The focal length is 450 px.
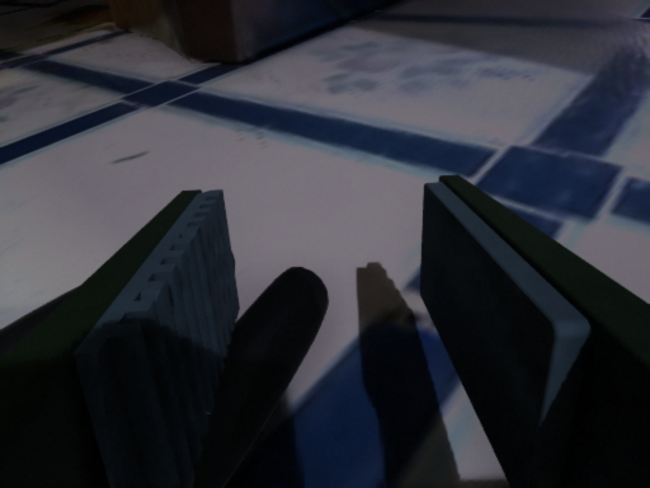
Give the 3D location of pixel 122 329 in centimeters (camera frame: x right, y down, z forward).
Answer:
(-1.7, 0.7, 3.8)

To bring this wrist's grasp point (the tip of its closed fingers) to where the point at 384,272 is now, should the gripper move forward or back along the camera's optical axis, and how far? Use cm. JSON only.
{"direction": "forward", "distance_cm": 3.8}

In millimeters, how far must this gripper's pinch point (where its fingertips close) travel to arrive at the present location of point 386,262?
45

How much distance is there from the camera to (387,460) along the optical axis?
0.263ft

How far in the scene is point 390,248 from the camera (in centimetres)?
12.9

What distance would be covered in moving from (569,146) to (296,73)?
173mm

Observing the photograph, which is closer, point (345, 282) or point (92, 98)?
point (345, 282)

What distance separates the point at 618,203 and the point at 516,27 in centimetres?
22.5

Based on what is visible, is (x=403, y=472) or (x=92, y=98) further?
(x=92, y=98)

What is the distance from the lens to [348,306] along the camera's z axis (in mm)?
112

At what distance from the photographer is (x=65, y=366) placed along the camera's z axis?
34mm

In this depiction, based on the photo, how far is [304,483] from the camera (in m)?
0.079

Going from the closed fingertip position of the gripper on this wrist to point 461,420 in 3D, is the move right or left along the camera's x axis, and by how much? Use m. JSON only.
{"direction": "right", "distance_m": 0.026}

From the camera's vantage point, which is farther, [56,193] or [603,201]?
[56,193]

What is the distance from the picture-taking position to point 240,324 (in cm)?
8.4

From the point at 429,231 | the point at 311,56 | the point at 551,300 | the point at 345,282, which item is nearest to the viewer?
the point at 551,300

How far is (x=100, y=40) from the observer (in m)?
0.450

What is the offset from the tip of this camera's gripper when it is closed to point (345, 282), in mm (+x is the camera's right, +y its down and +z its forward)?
(6, 10, 36)

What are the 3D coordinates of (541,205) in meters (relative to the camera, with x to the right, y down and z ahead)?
(0.067, -0.012, 0.137)

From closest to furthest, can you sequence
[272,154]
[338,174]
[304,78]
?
[338,174], [272,154], [304,78]

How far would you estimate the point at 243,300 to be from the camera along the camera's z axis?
118mm

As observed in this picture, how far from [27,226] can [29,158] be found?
0.238 ft

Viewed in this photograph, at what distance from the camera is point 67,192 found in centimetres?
18.1

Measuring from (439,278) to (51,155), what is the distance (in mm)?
214

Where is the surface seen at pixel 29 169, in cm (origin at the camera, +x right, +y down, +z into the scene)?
(-13.6, -3.4, 20.4)

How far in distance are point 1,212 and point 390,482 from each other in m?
0.176

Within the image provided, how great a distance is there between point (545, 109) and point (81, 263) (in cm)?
19.1
